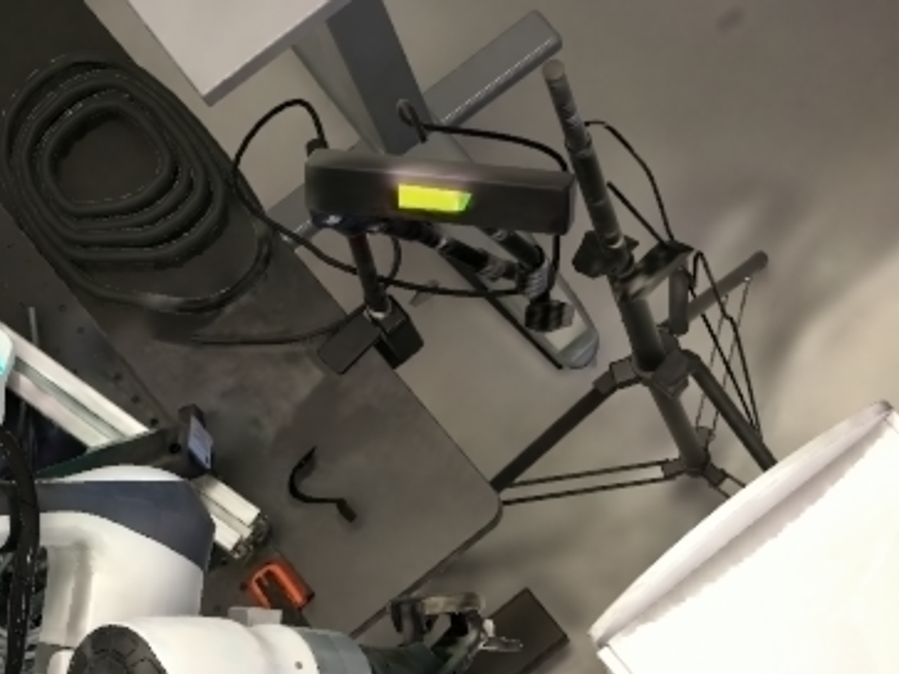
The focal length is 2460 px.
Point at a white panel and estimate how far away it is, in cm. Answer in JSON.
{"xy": [652, 583], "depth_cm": 162.1}
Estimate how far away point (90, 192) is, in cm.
200.0
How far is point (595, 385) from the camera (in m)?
2.168
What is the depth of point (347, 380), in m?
1.894
